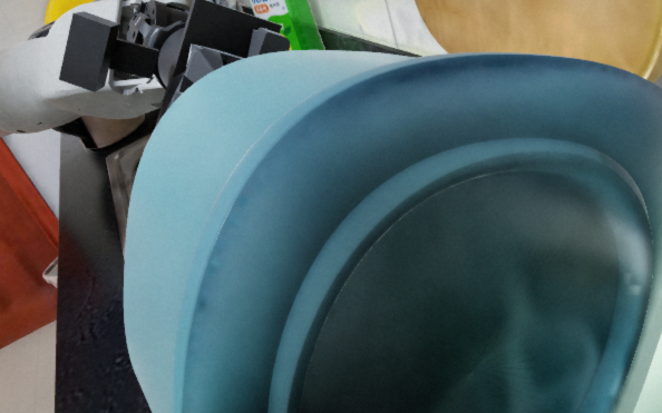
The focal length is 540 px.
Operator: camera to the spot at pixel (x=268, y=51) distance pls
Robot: 355 mm
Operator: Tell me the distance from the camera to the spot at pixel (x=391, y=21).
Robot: 776 mm
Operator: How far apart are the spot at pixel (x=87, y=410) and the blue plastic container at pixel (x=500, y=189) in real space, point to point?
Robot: 497 mm
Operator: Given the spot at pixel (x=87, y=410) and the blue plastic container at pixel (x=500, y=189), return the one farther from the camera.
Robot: The spot at pixel (x=87, y=410)
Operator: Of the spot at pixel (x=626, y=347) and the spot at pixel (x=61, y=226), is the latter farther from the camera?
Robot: Yes
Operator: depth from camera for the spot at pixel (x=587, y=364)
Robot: 151 mm
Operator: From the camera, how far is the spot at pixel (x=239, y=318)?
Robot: 87 mm
